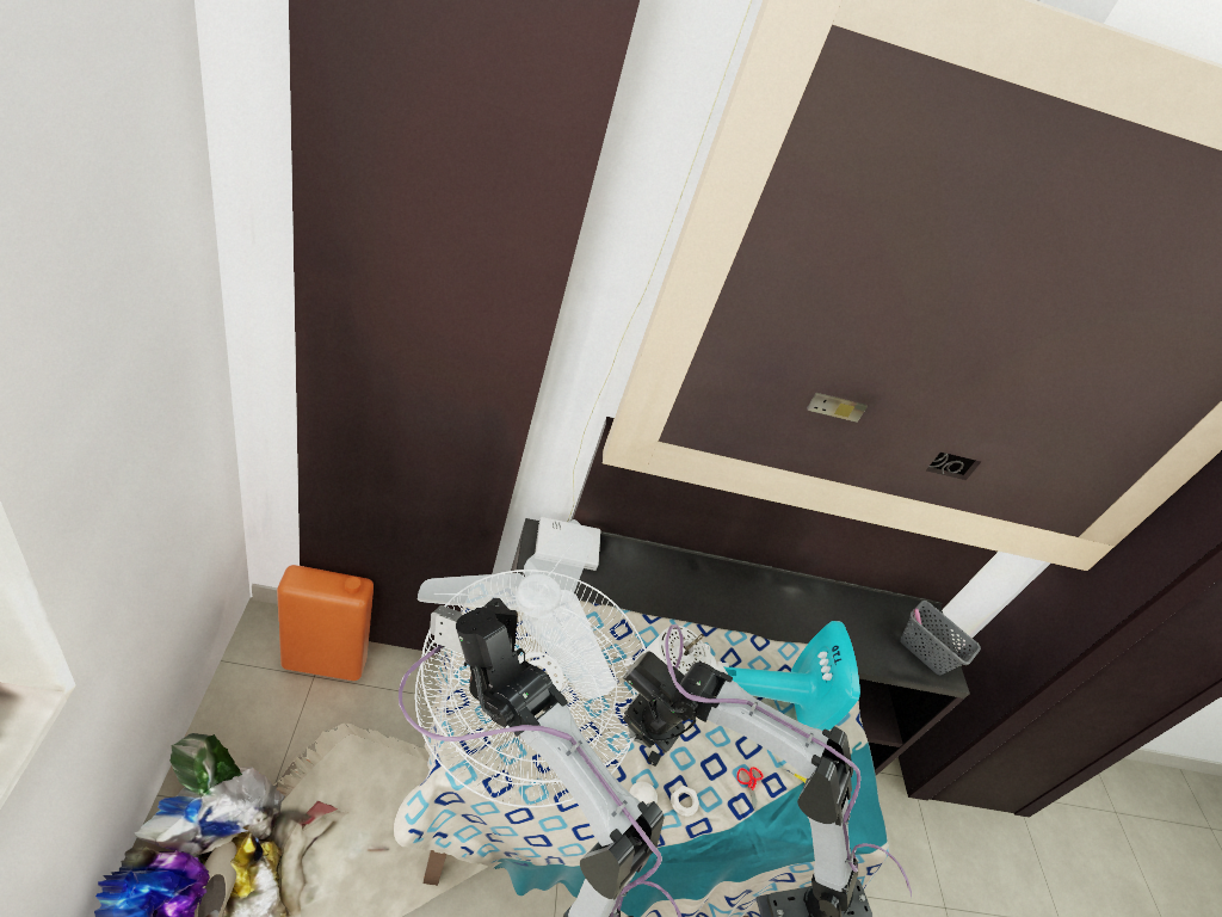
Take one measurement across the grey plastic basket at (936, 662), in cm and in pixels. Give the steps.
Physical size ≈ 13.5 cm
Edges: (921, 660), (953, 622)
Size in pixels = √((953 - 921)² + (660 - 622)²) = 50 px
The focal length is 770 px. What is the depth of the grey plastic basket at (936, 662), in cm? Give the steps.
Depth = focal length · physical size / size in pixels = 770 · 13.5 / 50 = 207.9 cm
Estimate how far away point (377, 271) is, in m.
1.489
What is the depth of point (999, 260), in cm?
142.0
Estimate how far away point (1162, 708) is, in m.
2.136
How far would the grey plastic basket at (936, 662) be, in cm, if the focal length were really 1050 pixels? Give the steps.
Depth = focal length · physical size / size in pixels = 1050 · 13.5 / 50 = 283.5 cm
